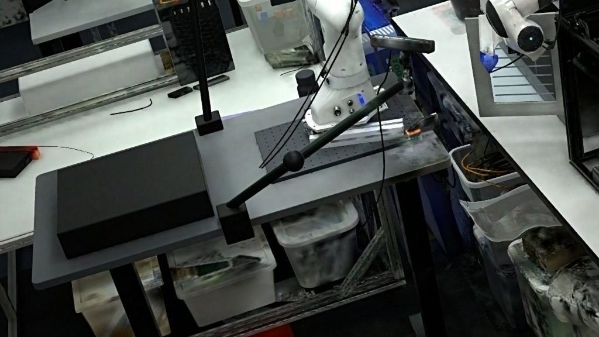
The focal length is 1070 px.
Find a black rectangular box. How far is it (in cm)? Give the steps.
Location: (105, 185)
Opposite edges: (56, 216), (204, 173)
Apparent size = sqrt((204 - 56)**2 + (216 - 173)**2) = 154 px
Actual size ~ 42.4 cm
Distance from the camera = focal length * actual size / apparent size = 1070 * 42.4 / 154 = 294.6 cm
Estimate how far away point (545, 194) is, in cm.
303.7
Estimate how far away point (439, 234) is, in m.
4.299
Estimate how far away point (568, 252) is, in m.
3.265
